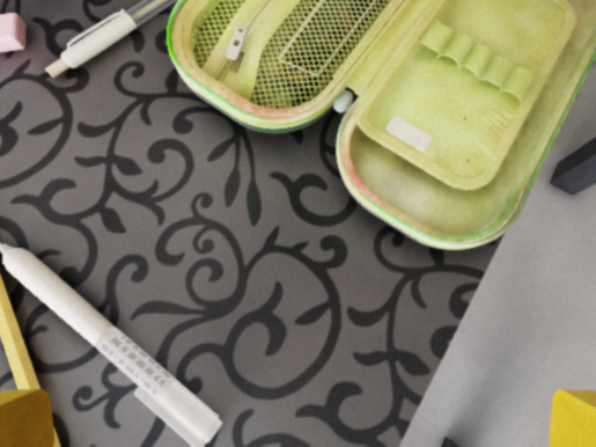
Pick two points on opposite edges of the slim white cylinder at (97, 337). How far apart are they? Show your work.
Actual size ≈ 13.1 cm
Endpoints: (1, 253), (212, 437)
Size in pixels = √((212 − 1)² + (437 − 253)²) = 280 px
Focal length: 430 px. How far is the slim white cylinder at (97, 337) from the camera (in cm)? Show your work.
Depth = focal length × actual size / size in pixels = 430 × 13.1 / 280 = 20.1 cm
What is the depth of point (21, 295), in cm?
20.9
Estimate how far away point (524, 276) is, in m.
0.66
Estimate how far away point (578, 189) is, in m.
0.69
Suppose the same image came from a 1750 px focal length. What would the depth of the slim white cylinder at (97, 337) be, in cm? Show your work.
Depth = focal length × actual size / size in pixels = 1750 × 13.1 / 280 = 81.9 cm
